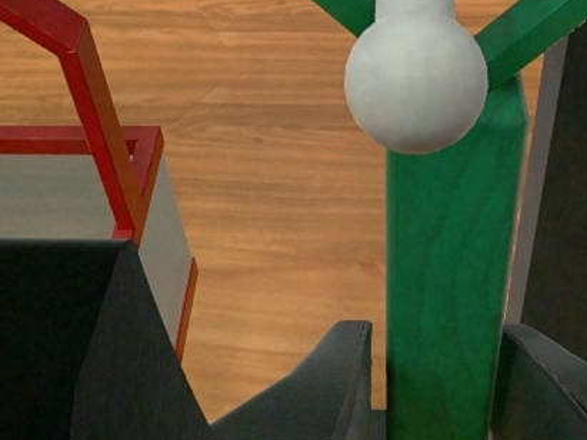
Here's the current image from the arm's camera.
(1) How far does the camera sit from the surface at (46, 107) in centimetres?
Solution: 45.5
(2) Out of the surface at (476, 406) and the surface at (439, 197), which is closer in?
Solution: surface at (439, 197)
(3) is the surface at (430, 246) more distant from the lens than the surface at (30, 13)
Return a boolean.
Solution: false
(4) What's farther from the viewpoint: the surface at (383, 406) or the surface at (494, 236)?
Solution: surface at (383, 406)
